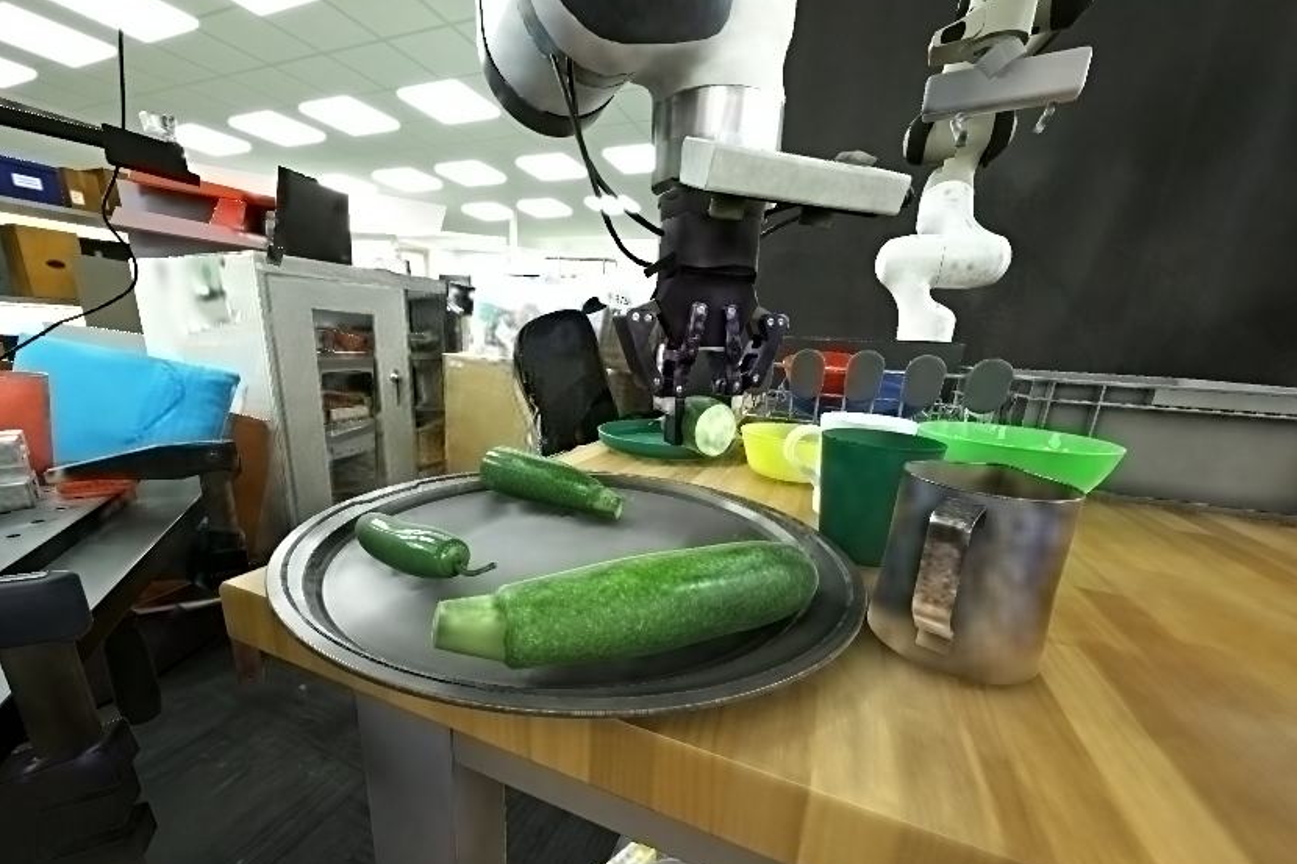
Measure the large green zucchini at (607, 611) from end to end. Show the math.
True span: about 17.6 cm
Opposite edges: (432, 647), (817, 570)
Apparent span = sqrt((817 - 432)^2 + (647 - 570)^2) = 393 px
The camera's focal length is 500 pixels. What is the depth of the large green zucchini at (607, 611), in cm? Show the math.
Depth = focal length * true span / apparent span = 500 * 17.6 / 393 = 22.4 cm
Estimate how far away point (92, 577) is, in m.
0.272
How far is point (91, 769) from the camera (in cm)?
19.4
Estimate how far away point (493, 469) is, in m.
0.420
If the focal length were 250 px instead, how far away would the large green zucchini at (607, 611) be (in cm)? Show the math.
Depth = focal length * true span / apparent span = 250 * 17.6 / 393 = 11.2 cm
